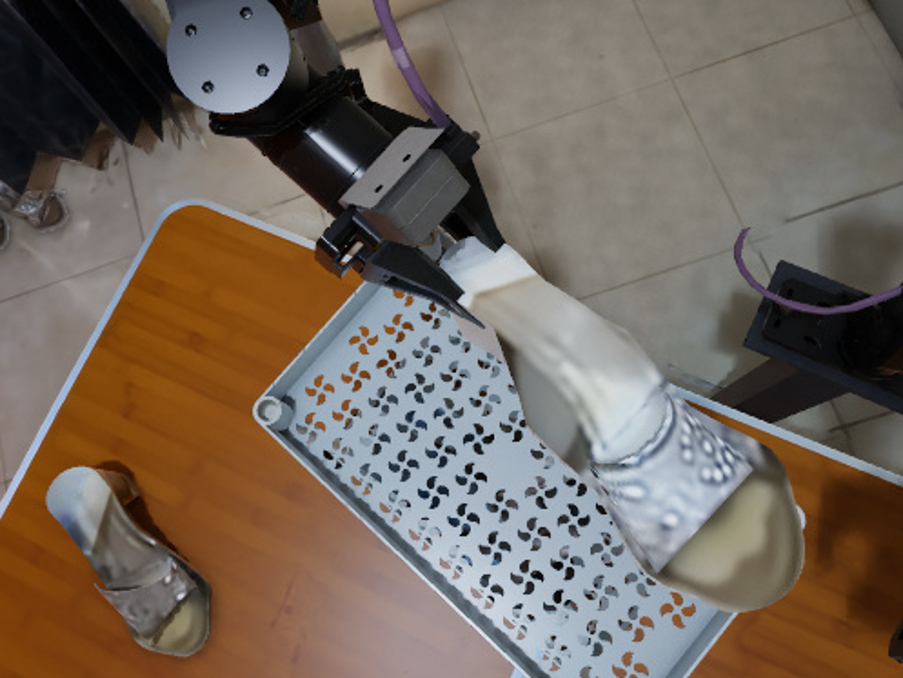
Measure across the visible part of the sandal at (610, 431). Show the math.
Physical span: about 20.3 cm
Edge pixels: (485, 328), (793, 583)
Apparent span = sqrt((793 - 485)^2 + (583 - 328)^2) = 400 px
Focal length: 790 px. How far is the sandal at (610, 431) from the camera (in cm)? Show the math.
Depth = focal length * physical span / apparent span = 790 * 20.3 / 400 = 40.1 cm
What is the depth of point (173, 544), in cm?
87.7
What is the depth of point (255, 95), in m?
0.360
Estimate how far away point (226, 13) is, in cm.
35.8
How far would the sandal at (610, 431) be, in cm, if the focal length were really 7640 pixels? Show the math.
Depth = focal length * physical span / apparent span = 7640 * 20.3 / 400 = 387.7 cm
